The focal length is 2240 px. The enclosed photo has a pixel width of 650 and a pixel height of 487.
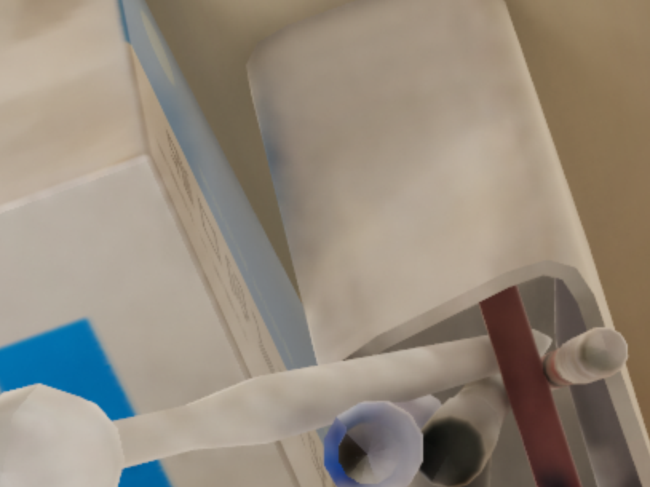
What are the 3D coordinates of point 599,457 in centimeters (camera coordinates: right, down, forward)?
(5.1, 4.0, 41.3)

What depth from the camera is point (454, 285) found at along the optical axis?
13.91 inches

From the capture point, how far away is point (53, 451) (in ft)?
0.773

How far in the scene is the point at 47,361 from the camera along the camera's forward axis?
1.182ft

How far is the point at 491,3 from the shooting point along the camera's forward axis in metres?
0.431

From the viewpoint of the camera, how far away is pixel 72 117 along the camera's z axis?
0.361 m

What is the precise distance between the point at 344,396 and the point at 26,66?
0.095 metres

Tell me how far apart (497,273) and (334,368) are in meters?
0.038

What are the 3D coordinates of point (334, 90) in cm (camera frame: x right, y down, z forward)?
(0.2, -2.8, 41.6)

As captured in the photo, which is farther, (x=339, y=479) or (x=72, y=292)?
(x=72, y=292)

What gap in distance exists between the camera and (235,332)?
368mm

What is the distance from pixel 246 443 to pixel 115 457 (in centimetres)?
5.3

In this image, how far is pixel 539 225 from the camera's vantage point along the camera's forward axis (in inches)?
14.21

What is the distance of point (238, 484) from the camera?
37.9 centimetres

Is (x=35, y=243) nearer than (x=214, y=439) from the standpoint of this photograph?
No

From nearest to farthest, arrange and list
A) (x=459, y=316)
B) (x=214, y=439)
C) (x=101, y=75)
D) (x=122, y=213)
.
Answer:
1. (x=214, y=439)
2. (x=122, y=213)
3. (x=101, y=75)
4. (x=459, y=316)
